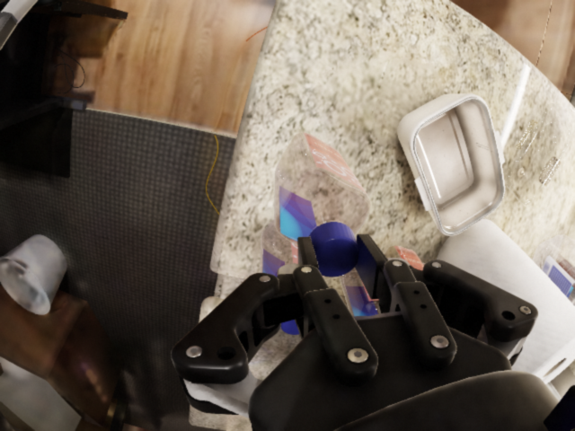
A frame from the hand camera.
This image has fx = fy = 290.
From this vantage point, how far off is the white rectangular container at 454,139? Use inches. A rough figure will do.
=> 14 inches
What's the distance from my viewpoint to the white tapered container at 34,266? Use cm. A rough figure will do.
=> 119 centimeters
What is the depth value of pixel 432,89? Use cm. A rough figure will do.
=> 33 centimeters
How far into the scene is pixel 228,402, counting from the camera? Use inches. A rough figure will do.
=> 3 inches
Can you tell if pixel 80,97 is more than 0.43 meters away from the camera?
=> Yes
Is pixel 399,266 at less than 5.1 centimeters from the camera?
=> No
